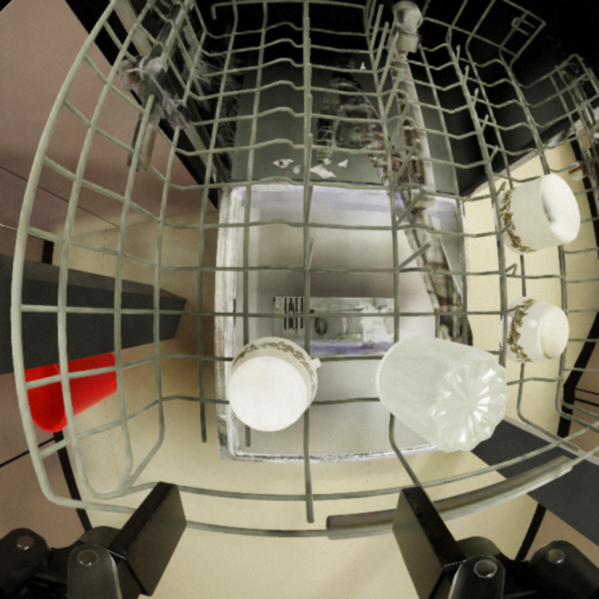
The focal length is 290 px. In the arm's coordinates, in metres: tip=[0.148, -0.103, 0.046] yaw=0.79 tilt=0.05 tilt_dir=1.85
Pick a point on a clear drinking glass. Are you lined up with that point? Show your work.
Clear drinking glass: pixel (423, 388)
Spot straight below the gripper: (289, 421)
Error right in the image ≈ 0.075 m
Error up in the image ≈ 0.024 m
Image right, in the arm's axes = (cos(yaw), sin(yaw)) = (cos(0.79), sin(0.79)) = (0.704, 0.710)
Image up, in the arm's axes = (-sin(yaw), cos(yaw)) = (-0.710, 0.704)
Move = error right * image right + error up * image up = 0.075 * (0.704, 0.710) + 0.024 * (-0.710, 0.704) = (0.036, 0.070) m
Target = tip + move = (0.148, -0.103) + (0.036, 0.070) = (0.184, -0.033) m
Distance to move = sqrt(0.036^2 + 0.070^2) = 0.079 m
Lined up (within 0.02 m)? 0.079 >= 0.02, so no
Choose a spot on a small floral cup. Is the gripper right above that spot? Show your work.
Small floral cup: pixel (537, 203)
Spot straight below the gripper: (289, 421)
Error right in the image ≈ 0.199 m
Error up in the image ≈ 0.153 m
Image right, in the arm's axes = (cos(yaw), sin(yaw)) = (cos(0.79), sin(0.79)) = (0.704, 0.710)
Image up, in the arm's axes = (-sin(yaw), cos(yaw)) = (-0.710, 0.704)
Move = error right * image right + error up * image up = 0.199 * (0.704, 0.710) + 0.153 * (-0.710, 0.704) = (0.031, 0.249) m
Target = tip + move = (0.148, -0.103) + (0.031, 0.249) = (0.179, 0.146) m
Distance to move = sqrt(0.031^2 + 0.249^2) = 0.251 m
Lined up (within 0.02 m)? 0.251 >= 0.02, so no
